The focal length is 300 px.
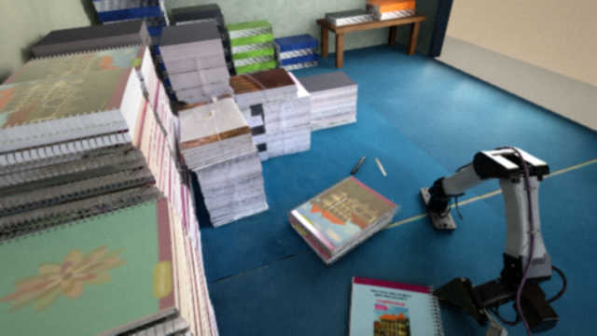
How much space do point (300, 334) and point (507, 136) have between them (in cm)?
131.8

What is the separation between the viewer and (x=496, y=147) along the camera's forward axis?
1.362 meters

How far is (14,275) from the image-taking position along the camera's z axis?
41.8 cm

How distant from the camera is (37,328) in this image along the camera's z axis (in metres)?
0.358

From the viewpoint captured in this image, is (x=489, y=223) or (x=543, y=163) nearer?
(x=543, y=163)

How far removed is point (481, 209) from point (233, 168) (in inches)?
34.98

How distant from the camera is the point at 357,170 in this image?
4.216ft

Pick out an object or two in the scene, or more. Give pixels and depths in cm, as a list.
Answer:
- green spiral notebook (106, 265): 42.5 cm

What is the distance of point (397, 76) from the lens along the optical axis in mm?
2060

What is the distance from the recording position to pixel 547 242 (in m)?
0.952

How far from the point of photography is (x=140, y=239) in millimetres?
459

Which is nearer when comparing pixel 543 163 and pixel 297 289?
pixel 543 163

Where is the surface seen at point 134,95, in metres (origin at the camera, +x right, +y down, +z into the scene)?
(-0.326, -0.144, 0.594)

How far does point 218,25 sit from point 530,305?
2.019 m

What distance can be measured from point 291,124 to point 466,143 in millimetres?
827

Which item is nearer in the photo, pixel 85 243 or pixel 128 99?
pixel 85 243

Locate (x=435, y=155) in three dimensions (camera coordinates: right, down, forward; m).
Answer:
(0.613, -0.056, 1.338)

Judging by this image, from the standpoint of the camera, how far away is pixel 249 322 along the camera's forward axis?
0.806 meters
